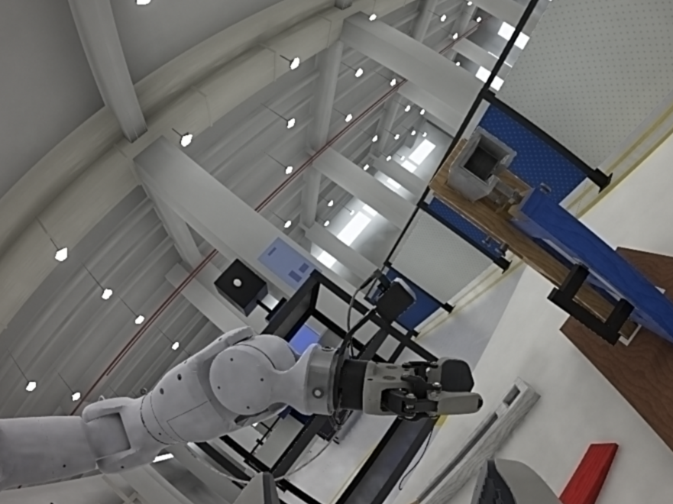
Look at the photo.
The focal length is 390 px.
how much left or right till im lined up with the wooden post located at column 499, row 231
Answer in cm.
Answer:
right 8.3
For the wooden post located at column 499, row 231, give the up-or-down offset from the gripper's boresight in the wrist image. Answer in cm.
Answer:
up 2.5
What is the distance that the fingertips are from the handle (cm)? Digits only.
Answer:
16.2
